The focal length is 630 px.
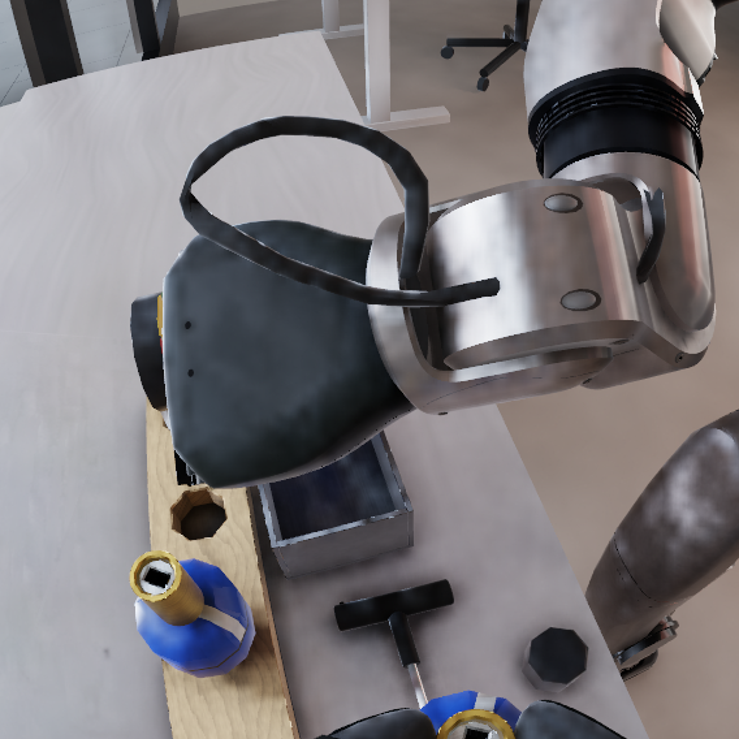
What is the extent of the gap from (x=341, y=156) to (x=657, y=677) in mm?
941

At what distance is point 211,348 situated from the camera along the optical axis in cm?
19.3

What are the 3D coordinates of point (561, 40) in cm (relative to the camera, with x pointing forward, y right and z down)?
(21.0, 7.1, -12.4)

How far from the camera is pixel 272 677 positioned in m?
0.268

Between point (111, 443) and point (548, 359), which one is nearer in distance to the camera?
point (548, 359)

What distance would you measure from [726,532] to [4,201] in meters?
0.730

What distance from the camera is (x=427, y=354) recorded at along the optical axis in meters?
0.200

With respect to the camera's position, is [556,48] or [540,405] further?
[540,405]

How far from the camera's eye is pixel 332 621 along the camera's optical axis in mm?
306

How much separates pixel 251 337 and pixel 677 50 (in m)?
0.203

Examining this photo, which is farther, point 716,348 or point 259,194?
point 716,348

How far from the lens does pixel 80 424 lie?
15.49 inches

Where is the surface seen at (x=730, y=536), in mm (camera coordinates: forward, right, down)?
(391, 253, 125)

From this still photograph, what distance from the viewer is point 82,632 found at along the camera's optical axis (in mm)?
303

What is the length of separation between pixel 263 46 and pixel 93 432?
0.643 meters

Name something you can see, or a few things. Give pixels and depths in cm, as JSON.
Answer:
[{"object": "vessel", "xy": [186, 632], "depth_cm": 23.4}, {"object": "dust cap", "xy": [556, 647], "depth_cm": 26.7}]

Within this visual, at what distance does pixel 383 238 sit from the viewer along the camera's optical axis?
166mm

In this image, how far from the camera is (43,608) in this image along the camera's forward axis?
31.1 cm
